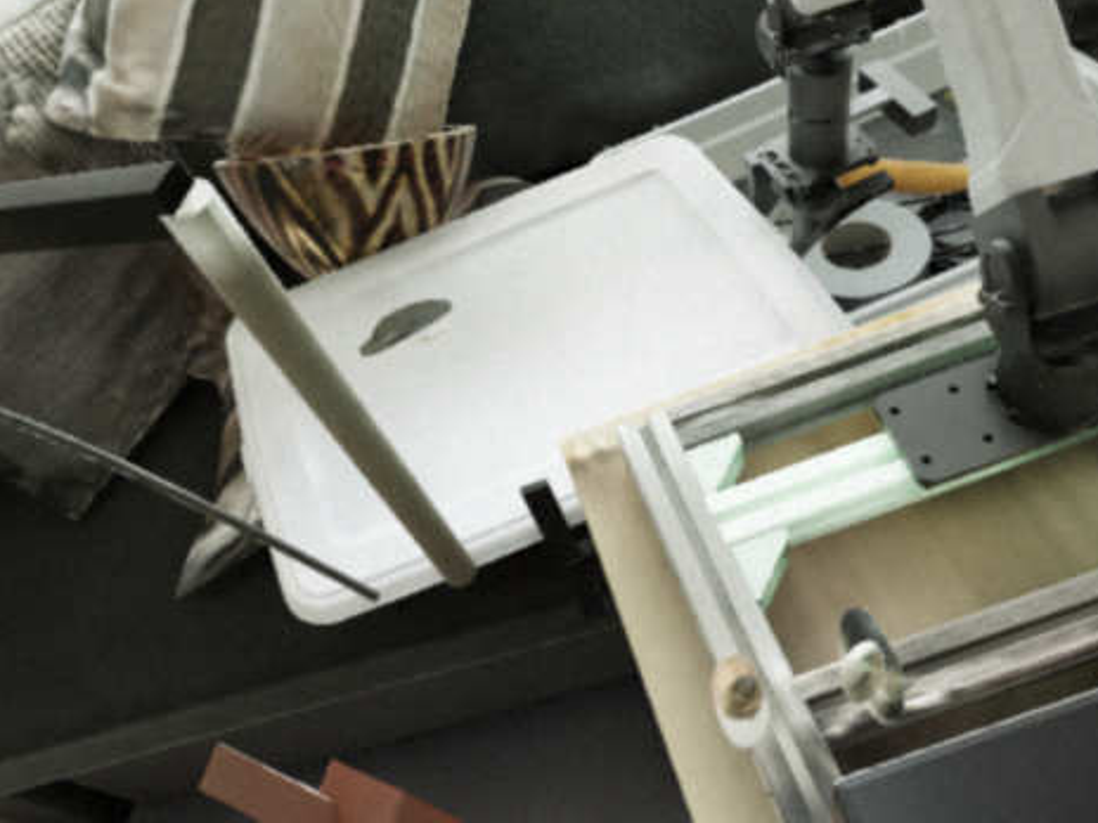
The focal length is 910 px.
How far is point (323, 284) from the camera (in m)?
1.006
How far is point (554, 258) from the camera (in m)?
0.982
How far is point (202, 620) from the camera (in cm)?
101.0
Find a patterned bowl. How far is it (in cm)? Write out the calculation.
Position in the image: (294, 206)
Edges: (250, 222), (461, 191)
Size in pixels = √((461 − 250)² + (222 − 191)²) = 213 px
Actual size ≈ 24.3 cm
Depth = focal length × actual size ÷ size in pixels = 910 × 24.3 ÷ 213 = 103.8 cm
